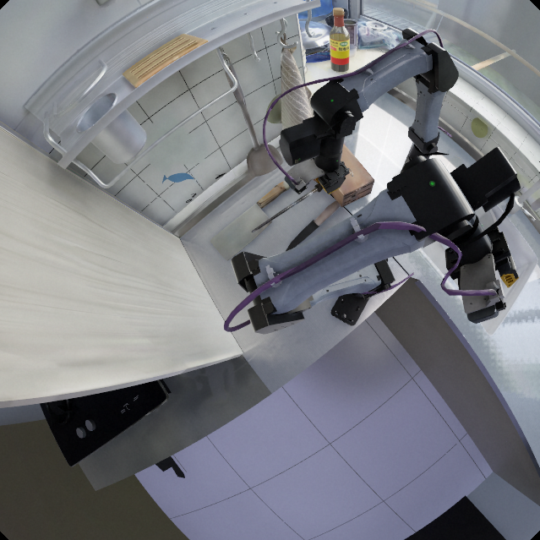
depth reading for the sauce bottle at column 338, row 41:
51.8 centimeters
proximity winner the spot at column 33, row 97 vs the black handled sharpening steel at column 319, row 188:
the spot at column 33, row 97
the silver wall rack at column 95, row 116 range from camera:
31.2 centimeters
